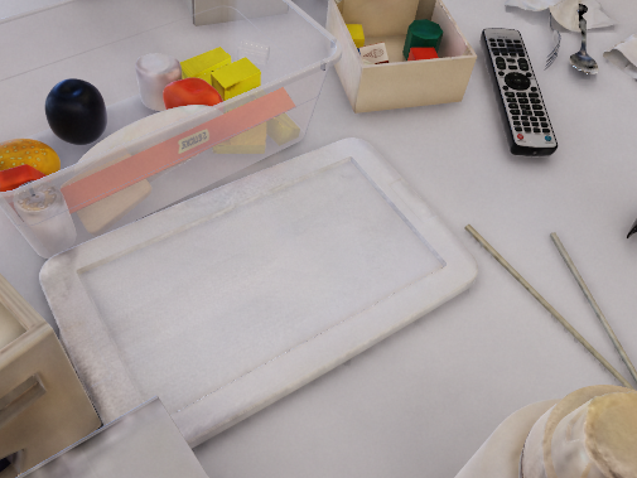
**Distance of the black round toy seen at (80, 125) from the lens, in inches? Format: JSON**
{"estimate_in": 23.3}

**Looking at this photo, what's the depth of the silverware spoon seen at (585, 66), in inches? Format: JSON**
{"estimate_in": 30.6}

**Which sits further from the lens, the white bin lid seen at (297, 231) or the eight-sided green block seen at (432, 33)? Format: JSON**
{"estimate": "eight-sided green block"}

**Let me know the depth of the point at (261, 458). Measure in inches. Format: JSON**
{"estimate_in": 18.1}

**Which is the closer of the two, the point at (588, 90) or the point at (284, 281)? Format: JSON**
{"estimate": "point at (284, 281)"}

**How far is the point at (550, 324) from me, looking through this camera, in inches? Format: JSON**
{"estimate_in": 21.6}

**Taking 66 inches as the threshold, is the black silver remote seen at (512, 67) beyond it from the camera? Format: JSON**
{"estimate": false}

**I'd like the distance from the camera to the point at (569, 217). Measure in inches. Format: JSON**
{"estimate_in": 24.6}

